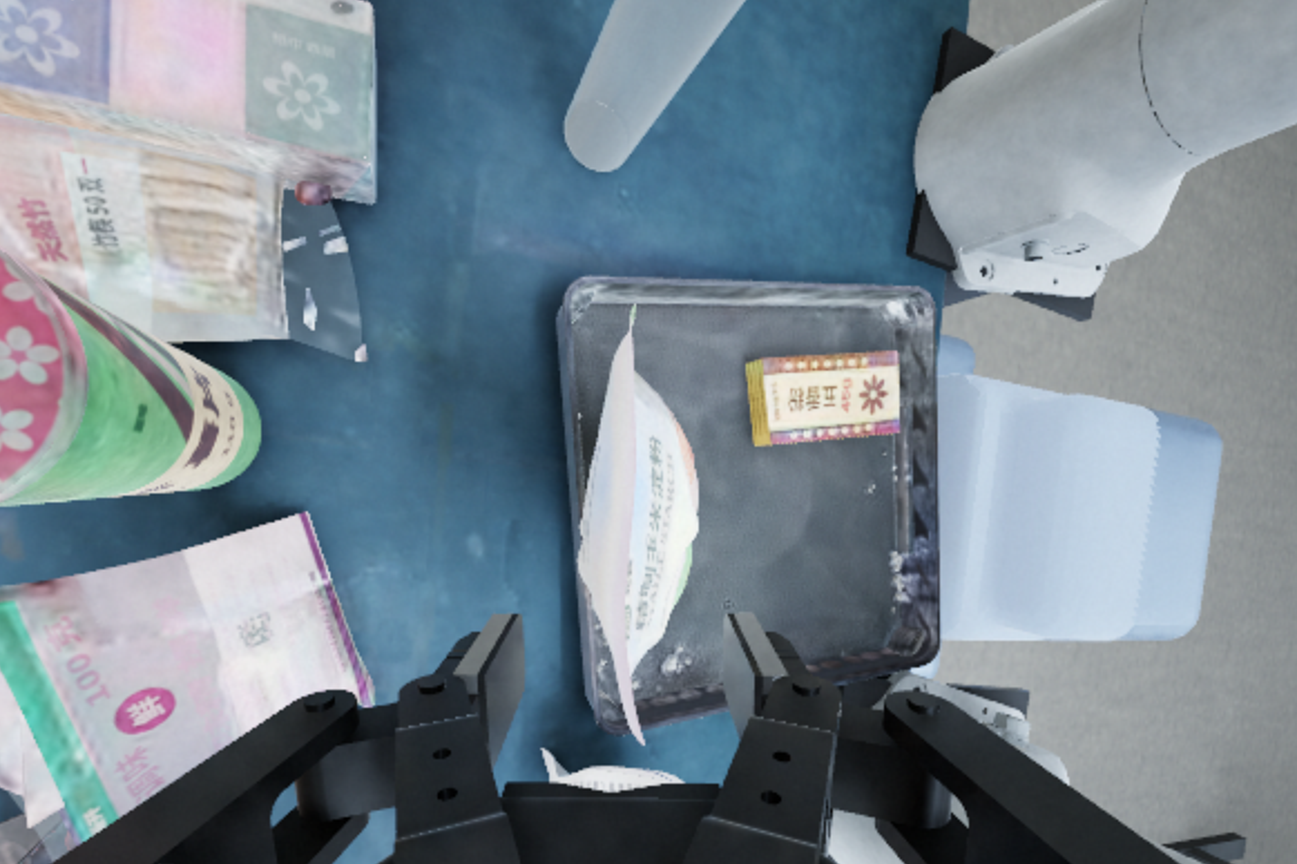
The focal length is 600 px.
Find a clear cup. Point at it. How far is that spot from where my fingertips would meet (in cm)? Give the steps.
Where the fingertips would meet: at (622, 654), depth: about 15.3 cm
Clear cup: at (652, 25), depth: about 25.7 cm
Ahead = object depth - fingertip depth = 25.7 - 15.3 = 10.4 cm
Right of the fingertips: about 1.5 cm
Down from the fingertips: about -24.5 cm
Distance = sqrt(ahead^2 + right^2 + down^2) = sqrt(10.4^2 + 1.5^2 + (-24.5)^2) = 26.7 cm
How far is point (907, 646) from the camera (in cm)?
46.0
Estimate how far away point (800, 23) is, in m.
0.419
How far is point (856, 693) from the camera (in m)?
0.463
